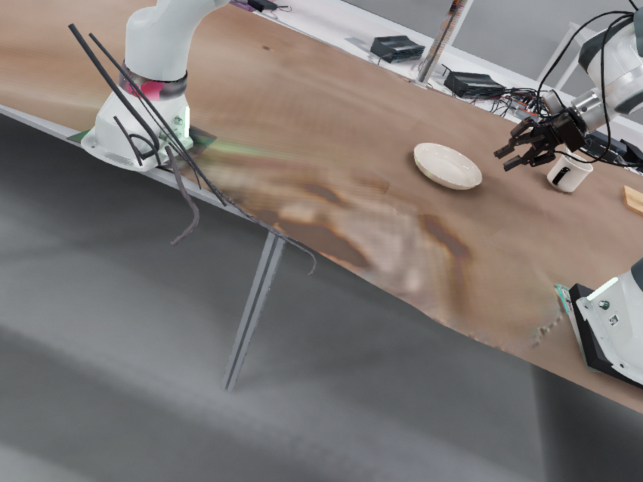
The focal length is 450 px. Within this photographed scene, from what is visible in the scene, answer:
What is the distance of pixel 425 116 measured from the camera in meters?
1.472

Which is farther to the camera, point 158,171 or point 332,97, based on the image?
point 332,97

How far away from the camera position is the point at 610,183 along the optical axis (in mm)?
1537

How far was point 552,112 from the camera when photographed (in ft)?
3.791

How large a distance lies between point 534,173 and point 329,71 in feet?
2.421

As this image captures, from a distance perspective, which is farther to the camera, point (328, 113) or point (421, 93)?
point (421, 93)

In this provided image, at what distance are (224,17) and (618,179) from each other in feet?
4.924

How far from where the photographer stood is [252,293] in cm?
106.3

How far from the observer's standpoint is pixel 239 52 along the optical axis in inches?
54.81

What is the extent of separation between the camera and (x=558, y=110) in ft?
3.780

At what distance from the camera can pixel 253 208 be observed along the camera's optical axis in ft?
2.822

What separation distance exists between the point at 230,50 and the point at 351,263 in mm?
912

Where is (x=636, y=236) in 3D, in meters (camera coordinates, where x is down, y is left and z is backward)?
(-0.014, -0.897, -1.298)

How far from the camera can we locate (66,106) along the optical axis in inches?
35.85

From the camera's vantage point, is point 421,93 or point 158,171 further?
point 421,93

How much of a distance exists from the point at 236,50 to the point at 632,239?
1.293m

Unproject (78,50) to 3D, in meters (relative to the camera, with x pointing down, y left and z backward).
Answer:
(-0.476, 0.607, -1.096)
